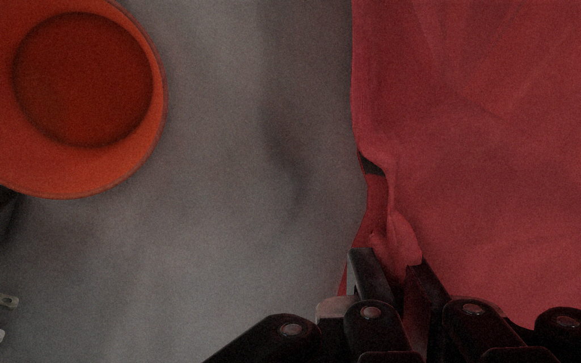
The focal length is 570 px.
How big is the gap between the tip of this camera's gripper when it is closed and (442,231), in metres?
0.025

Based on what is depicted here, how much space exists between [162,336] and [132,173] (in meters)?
0.085

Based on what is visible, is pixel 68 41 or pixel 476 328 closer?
pixel 476 328

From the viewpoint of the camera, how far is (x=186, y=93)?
0.195m

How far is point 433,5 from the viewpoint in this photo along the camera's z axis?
0.157m

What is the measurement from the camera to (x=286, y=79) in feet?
0.653

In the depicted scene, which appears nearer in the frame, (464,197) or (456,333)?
(456,333)

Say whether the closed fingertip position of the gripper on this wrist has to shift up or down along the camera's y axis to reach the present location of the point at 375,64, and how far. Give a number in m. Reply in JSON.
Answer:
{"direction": "up", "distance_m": 0.062}

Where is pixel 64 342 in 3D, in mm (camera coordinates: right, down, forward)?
(-83, 60, 210)

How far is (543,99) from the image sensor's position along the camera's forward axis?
0.181 metres

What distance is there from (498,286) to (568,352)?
0.252 feet

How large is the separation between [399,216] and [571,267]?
0.084 m

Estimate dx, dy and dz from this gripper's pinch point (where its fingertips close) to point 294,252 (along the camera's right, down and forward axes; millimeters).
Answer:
(-25, -3, 44)

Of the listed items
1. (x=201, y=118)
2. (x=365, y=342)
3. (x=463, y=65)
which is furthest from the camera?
(x=201, y=118)

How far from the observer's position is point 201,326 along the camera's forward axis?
0.217 m

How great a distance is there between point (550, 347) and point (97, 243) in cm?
14.9

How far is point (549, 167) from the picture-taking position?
188 mm

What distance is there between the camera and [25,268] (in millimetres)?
201

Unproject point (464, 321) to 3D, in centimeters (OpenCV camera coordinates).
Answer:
(3.7, 3.0, 12.0)

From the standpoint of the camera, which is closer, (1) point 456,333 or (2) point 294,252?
(1) point 456,333

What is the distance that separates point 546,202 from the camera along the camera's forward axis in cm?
19.1

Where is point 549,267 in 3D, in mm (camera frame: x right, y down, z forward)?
(91, 30, 200)

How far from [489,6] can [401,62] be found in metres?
0.031

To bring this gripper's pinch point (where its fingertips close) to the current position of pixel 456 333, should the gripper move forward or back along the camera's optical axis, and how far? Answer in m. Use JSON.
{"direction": "back", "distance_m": 0.053}

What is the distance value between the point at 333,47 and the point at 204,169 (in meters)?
0.062

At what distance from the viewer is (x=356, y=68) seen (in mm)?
156

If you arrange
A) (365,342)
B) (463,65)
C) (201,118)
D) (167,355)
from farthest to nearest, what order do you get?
(167,355) > (201,118) > (463,65) > (365,342)
